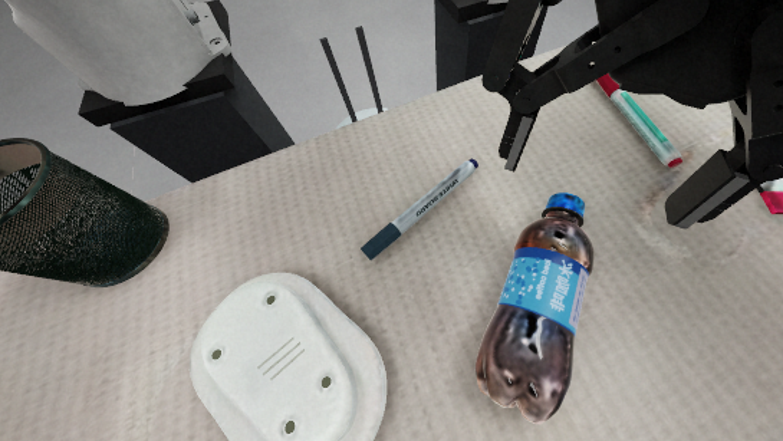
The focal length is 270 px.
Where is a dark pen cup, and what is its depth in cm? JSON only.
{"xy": [130, 253], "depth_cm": 23.4}
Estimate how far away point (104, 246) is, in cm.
21.5
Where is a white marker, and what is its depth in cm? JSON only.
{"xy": [447, 186], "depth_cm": 25.9}
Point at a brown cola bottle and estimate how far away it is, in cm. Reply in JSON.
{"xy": [545, 275], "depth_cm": 17.8}
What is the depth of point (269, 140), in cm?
46.9
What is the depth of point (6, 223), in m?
0.17
